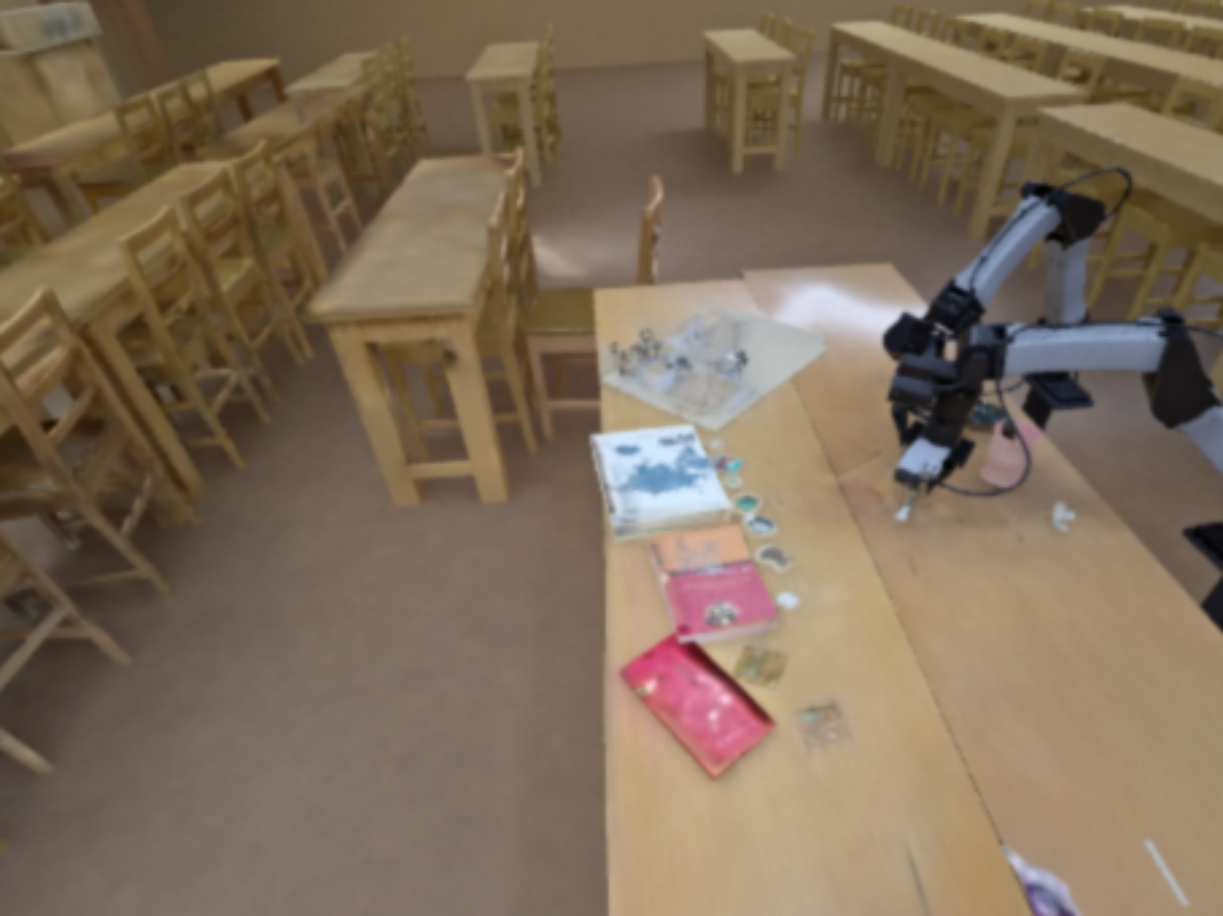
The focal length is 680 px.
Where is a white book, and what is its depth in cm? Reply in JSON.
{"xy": [653, 486], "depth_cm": 122.6}
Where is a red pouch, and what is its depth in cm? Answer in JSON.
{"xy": [715, 734], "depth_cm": 87.5}
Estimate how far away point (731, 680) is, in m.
0.937
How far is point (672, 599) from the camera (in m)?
1.040
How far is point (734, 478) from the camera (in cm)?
128.7
